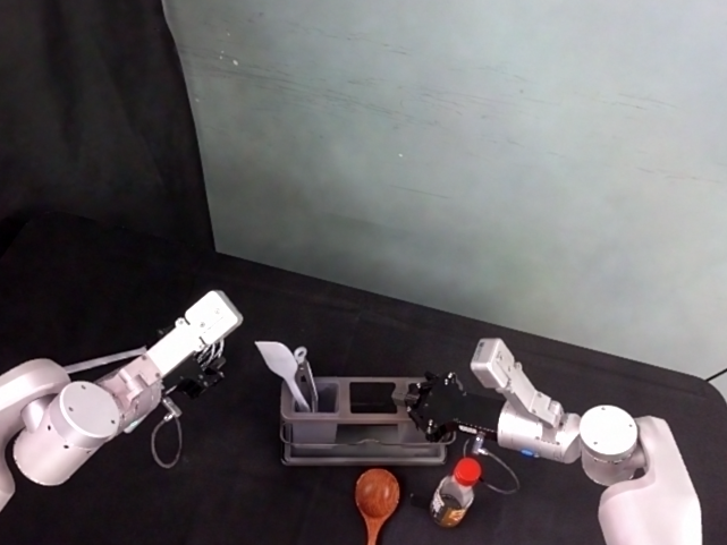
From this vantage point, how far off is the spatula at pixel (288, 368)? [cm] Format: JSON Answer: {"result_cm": 88}
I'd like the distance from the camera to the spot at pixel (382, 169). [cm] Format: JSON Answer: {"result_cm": 138}
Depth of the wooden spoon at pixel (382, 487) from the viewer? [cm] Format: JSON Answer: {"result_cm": 102}
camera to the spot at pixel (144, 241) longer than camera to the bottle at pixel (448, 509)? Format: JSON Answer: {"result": true}
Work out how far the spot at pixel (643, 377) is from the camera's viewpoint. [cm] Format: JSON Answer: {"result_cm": 116}
